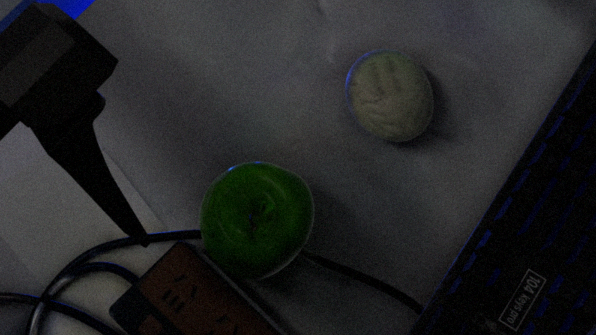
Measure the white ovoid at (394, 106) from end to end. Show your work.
True span ≈ 7.1 cm
Opposite edges: (368, 52), (411, 139)
Apparent span = √((411 - 368)² + (139 - 52)²) = 97 px
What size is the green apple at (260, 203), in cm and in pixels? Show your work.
True span ≈ 7.9 cm
Opposite edges: (233, 274), (276, 165)
Apparent span = √((276 - 233)² + (274 - 165)²) = 117 px
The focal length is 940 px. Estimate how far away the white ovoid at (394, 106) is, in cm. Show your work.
Distance = focal length · true span / apparent span = 940 · 7.1 / 97 = 68.8 cm
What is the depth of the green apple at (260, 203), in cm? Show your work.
Distance = focal length · true span / apparent span = 940 · 7.9 / 117 = 63.5 cm
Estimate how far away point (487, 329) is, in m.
0.64
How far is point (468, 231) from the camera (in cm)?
69.0
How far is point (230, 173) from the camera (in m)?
0.64
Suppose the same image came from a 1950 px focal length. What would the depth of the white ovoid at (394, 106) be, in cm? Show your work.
Distance = focal length · true span / apparent span = 1950 · 7.1 / 97 = 142.7 cm
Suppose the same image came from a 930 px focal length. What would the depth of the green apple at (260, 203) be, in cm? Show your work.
Distance = focal length · true span / apparent span = 930 · 7.9 / 117 = 62.8 cm
